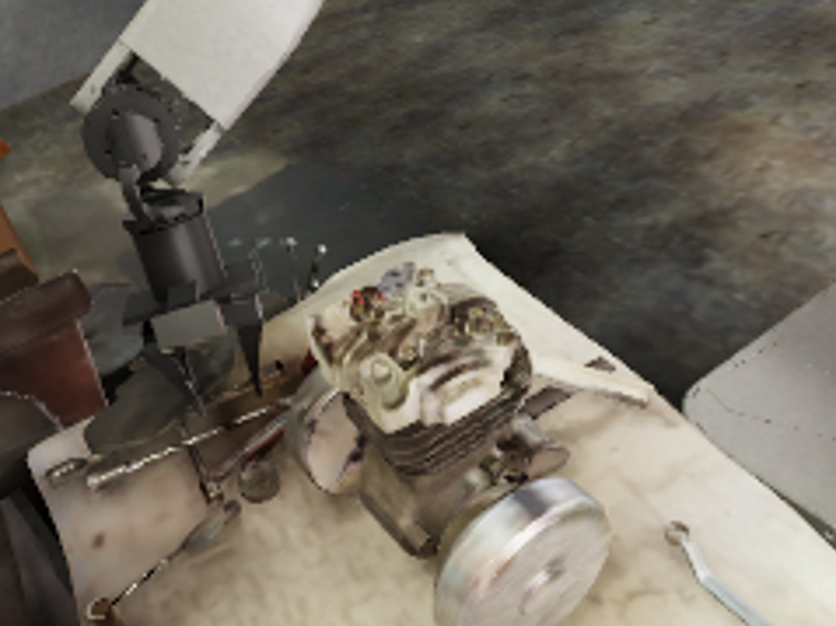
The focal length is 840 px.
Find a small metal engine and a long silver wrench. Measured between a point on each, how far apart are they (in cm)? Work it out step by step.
Small metal engine: pixel (540, 550), depth ≈ 49.0 cm
Long silver wrench: pixel (732, 603), depth ≈ 54.2 cm
Offset across the image ≈ 14.7 cm
Depth offset = 54.2 − 49.0 = 5.2 cm
Total distance = √(offset across the image² + depth offset²) = √(14.7² + 5.2²) = 15.6 cm
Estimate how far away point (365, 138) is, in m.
1.764
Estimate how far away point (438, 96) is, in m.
1.839
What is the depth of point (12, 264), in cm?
129.7
